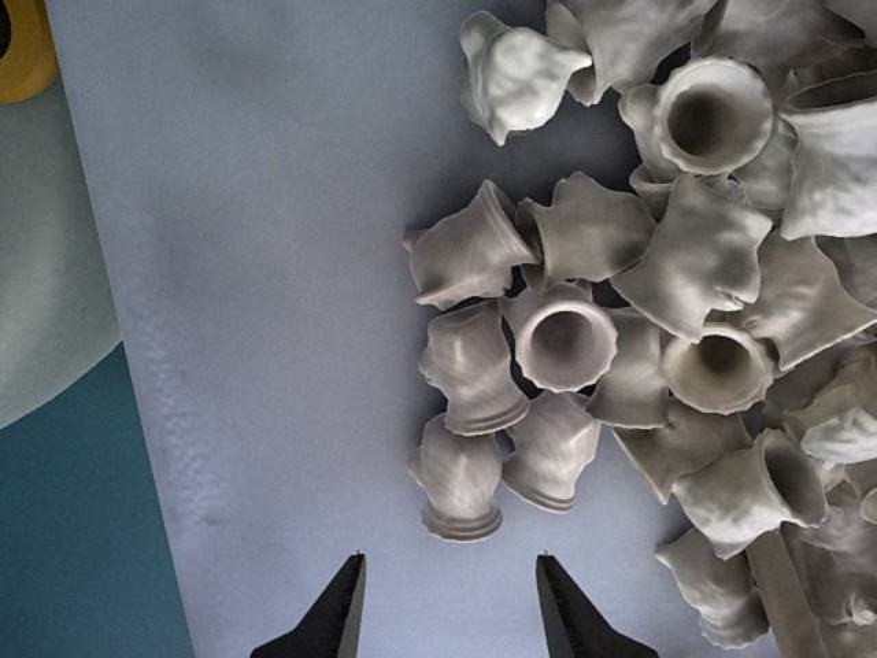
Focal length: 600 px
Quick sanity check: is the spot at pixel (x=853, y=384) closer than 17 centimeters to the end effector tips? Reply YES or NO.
YES.
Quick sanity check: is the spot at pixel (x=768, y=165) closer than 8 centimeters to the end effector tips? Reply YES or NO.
NO.
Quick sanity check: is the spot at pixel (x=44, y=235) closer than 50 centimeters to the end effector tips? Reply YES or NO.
YES.
